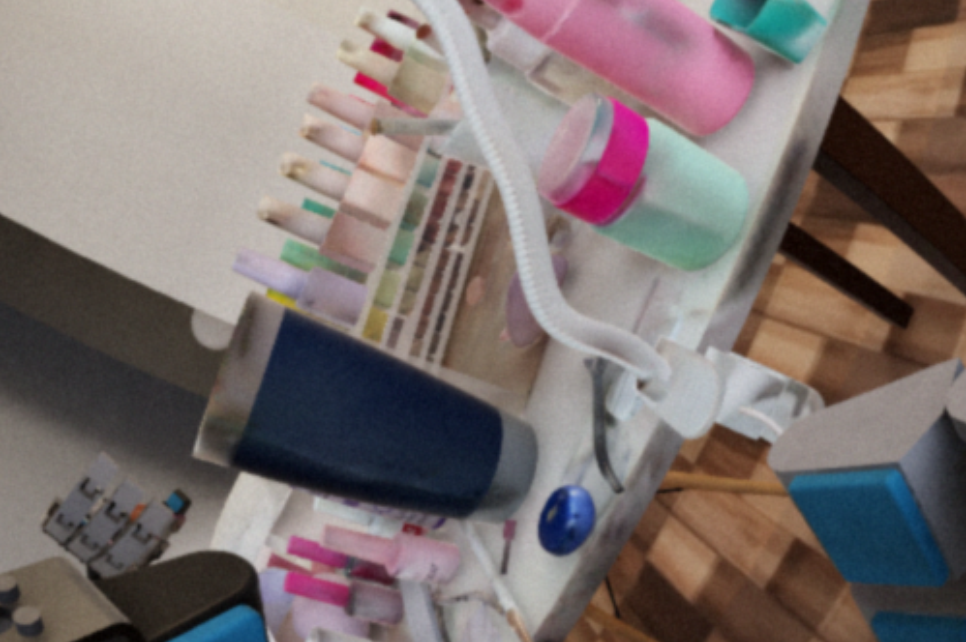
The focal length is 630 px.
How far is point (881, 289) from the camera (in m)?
0.878
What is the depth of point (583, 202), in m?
0.240
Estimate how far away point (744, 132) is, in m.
0.283
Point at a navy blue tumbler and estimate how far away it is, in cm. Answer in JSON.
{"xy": [444, 436], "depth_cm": 29.6}
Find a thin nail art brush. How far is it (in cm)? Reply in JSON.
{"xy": [512, 619], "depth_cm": 26.4}
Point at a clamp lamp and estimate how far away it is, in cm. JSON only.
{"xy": [661, 379], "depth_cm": 22.2}
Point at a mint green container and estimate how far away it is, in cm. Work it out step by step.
Location: (647, 194)
Edges: (631, 247), (686, 139)
Apparent size = √((686 − 631)² + (247 − 139)²) = 121 px
True size ≈ 5.0 cm
Depth = focal length × true size ÷ apparent size = 630 × 5.0 ÷ 121 = 26.0 cm
